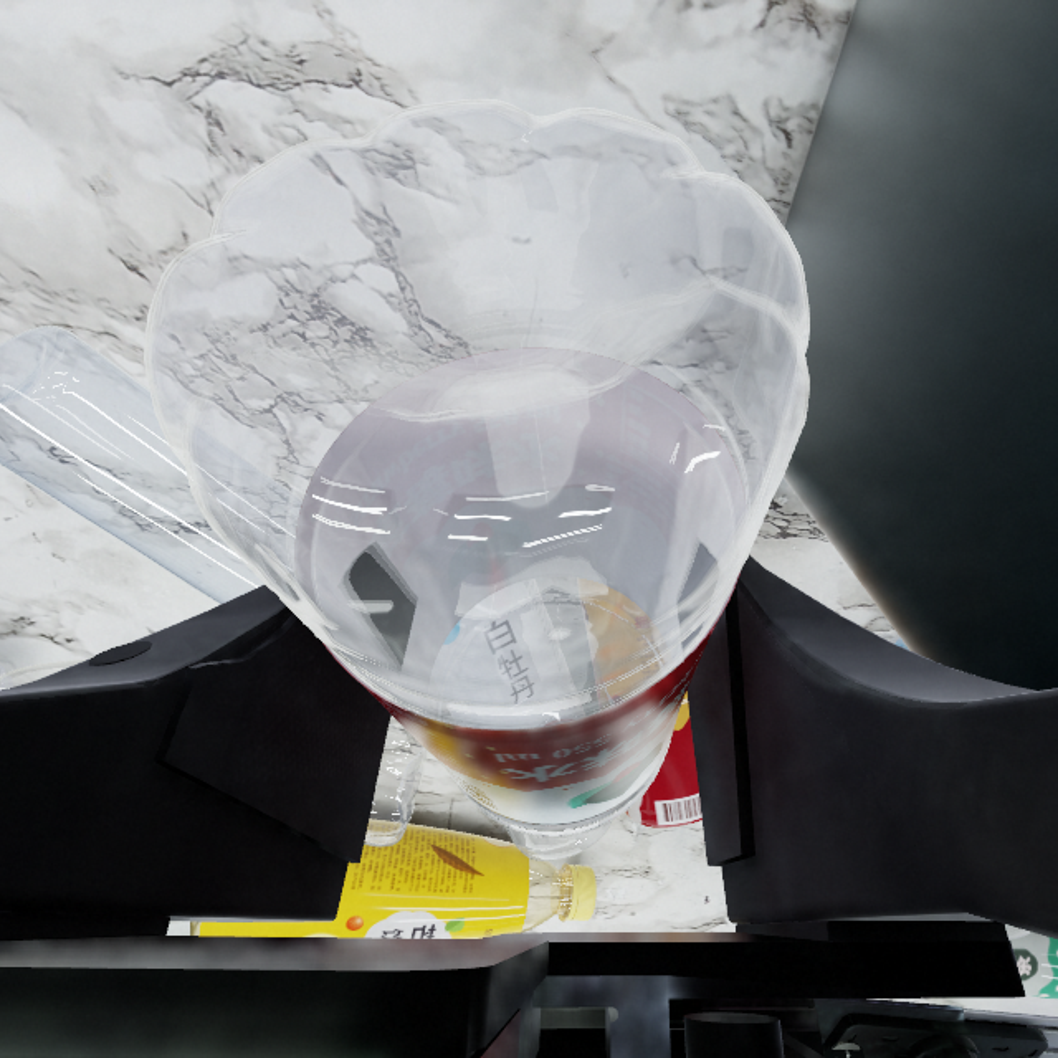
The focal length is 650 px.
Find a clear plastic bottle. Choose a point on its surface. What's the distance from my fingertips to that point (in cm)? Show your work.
Where the fingertips would meet: at (546, 506), depth ≈ 13.9 cm
Clear plastic bottle: at (366, 407), depth ≈ 4.7 cm
Ahead = object depth − fingertip depth = 4.7 − 13.9 = -9.2 cm
Right of the fingertips ≈ -0.6 cm
Down from the fingertips ≈ -0.4 cm
Distance = √(ahead² + right² + down²) = √((-9.2)² + (-0.6)² + (-0.4)²) = 9.2 cm
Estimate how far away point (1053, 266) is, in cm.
11.8
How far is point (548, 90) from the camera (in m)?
0.256
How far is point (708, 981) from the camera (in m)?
0.068
